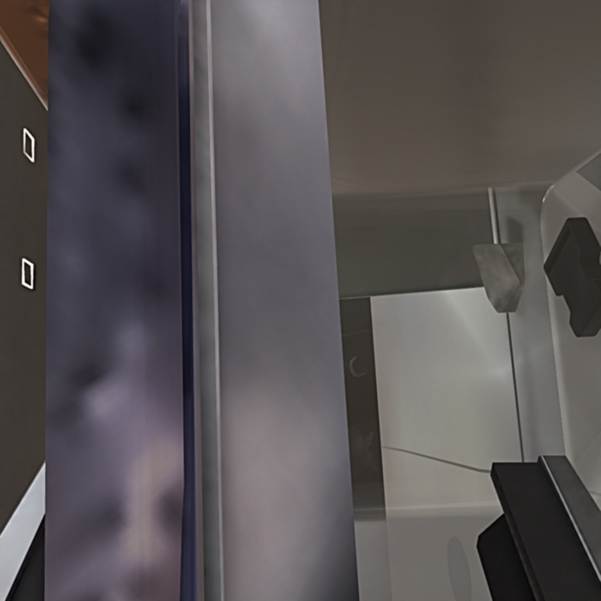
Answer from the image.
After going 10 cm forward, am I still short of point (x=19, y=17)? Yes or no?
yes
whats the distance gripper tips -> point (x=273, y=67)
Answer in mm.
72
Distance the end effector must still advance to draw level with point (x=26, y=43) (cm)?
23.5
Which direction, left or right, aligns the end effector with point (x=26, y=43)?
left
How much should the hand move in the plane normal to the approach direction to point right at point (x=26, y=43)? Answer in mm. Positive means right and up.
-129, 44
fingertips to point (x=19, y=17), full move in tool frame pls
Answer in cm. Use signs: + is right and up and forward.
-12.4, 5.6, 22.0
